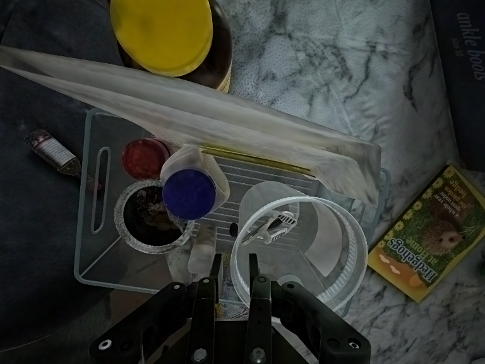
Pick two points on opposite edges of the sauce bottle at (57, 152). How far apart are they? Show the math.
Real span ≈ 4.8 cm
Endpoints: (49, 163), (63, 146)
Span in the image = √((63 - 49)² + (163 - 146)²) = 22 px
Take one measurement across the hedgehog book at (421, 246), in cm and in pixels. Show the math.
Real span ≈ 18.4 cm
Endpoints: (390, 281), (475, 188)
Span in the image = √((475 - 390)² + (281 - 188)²) = 126 px
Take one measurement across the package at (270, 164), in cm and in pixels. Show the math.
Real span ≈ 7.8 cm
Endpoints: (204, 150), (309, 173)
Span in the image = √((309 - 204)² + (173 - 150)²) = 107 px
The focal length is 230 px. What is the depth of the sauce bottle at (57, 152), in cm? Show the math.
Depth = focal length × real span / span in the image = 230 × 4.8 / 22 = 50.2 cm
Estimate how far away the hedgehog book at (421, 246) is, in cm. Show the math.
Depth = focal length × real span / span in the image = 230 × 18.4 / 126 = 33.6 cm
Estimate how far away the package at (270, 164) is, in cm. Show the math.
Depth = focal length × real span / span in the image = 230 × 7.8 / 107 = 16.8 cm
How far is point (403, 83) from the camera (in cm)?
30.5
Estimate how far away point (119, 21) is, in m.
0.129
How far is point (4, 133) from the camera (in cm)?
53.6
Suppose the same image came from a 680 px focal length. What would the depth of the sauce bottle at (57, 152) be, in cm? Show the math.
Depth = focal length × real span / span in the image = 680 × 4.8 / 22 = 148.4 cm
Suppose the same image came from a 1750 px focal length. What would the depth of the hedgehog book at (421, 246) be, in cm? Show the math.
Depth = focal length × real span / span in the image = 1750 × 18.4 / 126 = 255.6 cm
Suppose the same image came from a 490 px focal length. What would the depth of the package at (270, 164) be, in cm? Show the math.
Depth = focal length × real span / span in the image = 490 × 7.8 / 107 = 35.7 cm
